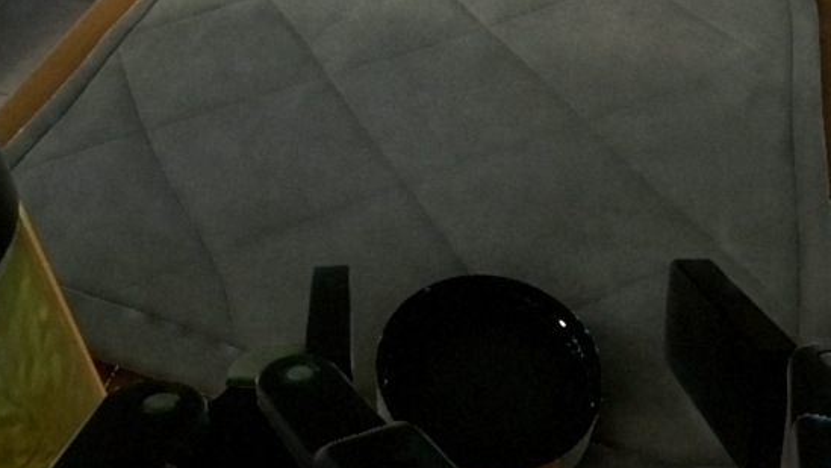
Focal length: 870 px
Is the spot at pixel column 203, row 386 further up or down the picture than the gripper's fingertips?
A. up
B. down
B. down
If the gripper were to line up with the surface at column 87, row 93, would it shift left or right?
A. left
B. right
A. left
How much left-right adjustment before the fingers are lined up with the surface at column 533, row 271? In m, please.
right by 0.012 metres
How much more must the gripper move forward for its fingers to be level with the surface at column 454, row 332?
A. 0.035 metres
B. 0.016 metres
B. 0.016 metres
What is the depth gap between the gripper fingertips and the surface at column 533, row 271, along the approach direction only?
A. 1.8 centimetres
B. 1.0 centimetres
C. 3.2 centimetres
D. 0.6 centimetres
C. 3.2 centimetres
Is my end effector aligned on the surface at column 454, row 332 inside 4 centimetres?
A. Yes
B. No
A. Yes
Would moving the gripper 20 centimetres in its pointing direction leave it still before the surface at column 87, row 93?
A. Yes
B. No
B. No
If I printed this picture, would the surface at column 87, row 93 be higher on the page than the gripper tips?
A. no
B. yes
B. yes
